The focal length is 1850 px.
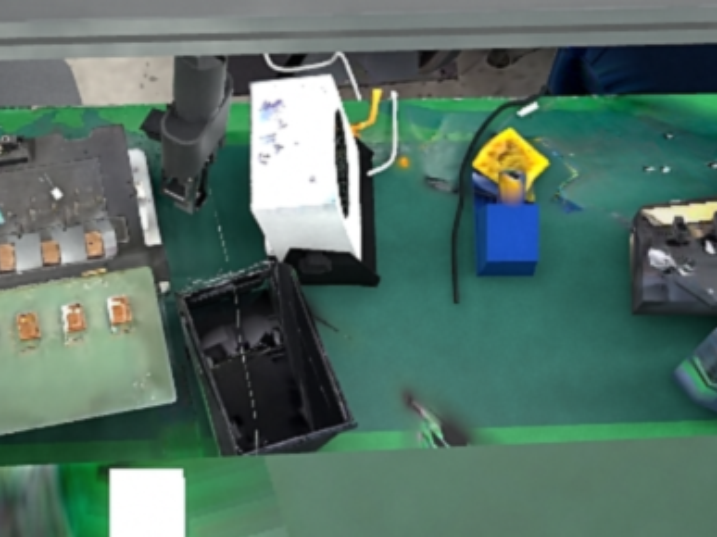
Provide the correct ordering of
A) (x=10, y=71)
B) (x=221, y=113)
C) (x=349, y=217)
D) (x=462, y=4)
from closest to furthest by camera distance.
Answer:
(x=462, y=4), (x=221, y=113), (x=349, y=217), (x=10, y=71)

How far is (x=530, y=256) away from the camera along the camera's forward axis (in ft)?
6.53

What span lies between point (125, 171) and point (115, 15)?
1105 millimetres

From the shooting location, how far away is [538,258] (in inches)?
78.40

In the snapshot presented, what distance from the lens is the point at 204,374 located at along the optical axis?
1843mm

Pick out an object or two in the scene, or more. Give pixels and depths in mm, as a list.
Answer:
- white rectangular box (306, 150): 1811 mm
- black open plastic bin (282, 399): 1965 mm
- flat rectangular fixture (2, 332): 1825 mm

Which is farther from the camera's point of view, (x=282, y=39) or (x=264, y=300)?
(x=264, y=300)

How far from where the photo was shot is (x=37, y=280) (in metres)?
1.87

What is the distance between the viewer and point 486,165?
2.06 meters

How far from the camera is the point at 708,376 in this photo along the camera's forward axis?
1944 mm

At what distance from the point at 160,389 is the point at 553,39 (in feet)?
3.34

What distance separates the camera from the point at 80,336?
183.2 cm

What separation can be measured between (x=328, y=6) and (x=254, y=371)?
116.7 cm

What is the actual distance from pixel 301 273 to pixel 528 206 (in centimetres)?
25.5

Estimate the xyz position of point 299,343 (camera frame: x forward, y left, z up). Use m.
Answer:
(1.923, 0.062, -0.078)

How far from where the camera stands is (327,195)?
1.79m

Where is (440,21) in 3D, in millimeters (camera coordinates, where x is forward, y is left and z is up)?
(845, -37, 113)

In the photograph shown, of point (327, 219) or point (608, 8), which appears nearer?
point (608, 8)
